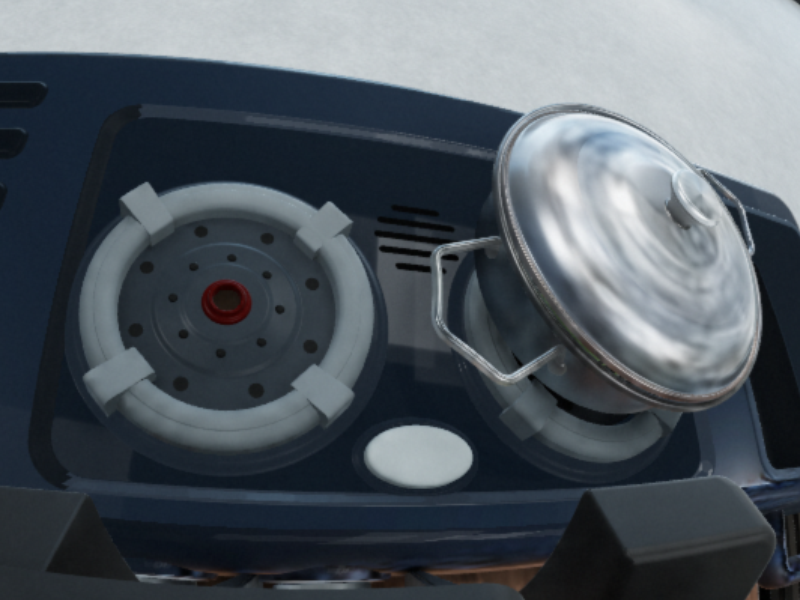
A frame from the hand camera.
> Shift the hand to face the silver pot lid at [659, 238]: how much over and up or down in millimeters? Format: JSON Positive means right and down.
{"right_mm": 80, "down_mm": -95}
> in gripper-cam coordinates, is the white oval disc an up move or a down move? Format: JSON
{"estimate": "up"}
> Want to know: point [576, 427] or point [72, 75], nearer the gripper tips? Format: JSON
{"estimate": "point [576, 427]"}
